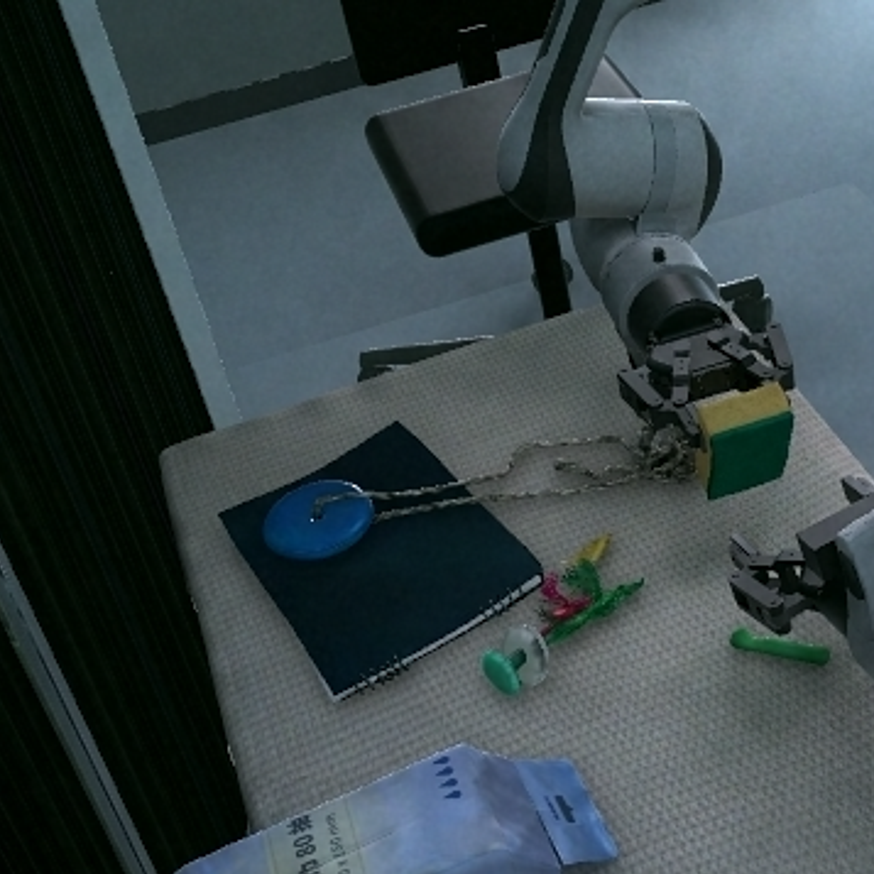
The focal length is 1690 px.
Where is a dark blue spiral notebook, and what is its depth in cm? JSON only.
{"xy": [427, 593], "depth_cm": 144.8}
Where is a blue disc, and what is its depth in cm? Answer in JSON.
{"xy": [334, 537], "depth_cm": 150.3}
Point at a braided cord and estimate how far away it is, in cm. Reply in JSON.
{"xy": [664, 471], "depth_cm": 152.6}
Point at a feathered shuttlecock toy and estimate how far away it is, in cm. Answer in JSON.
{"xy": [507, 674], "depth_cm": 132.4}
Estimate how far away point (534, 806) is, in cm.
120.4
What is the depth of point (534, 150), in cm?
132.3
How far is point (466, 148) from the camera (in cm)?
264.7
